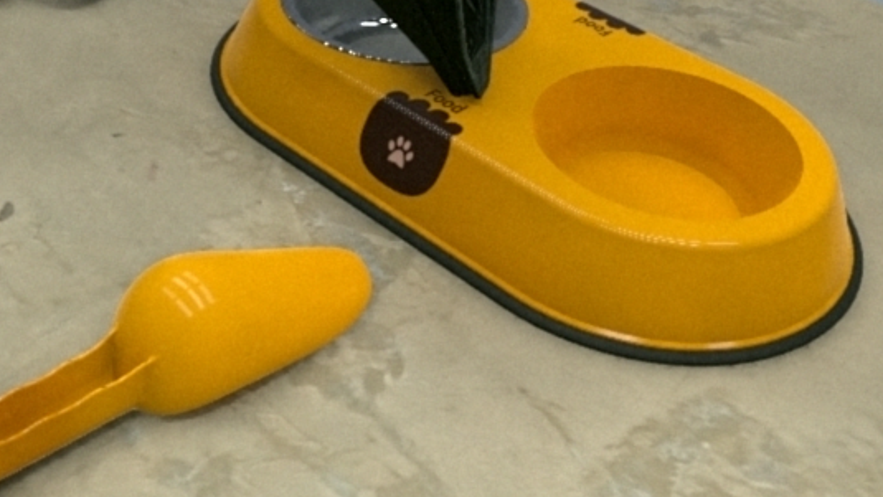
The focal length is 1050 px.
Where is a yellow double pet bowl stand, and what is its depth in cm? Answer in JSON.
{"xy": [654, 169], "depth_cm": 54.3}
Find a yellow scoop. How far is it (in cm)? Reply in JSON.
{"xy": [245, 316], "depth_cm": 39.2}
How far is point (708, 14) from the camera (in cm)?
68.6
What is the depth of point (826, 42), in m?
0.671
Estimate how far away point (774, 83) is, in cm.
62.7
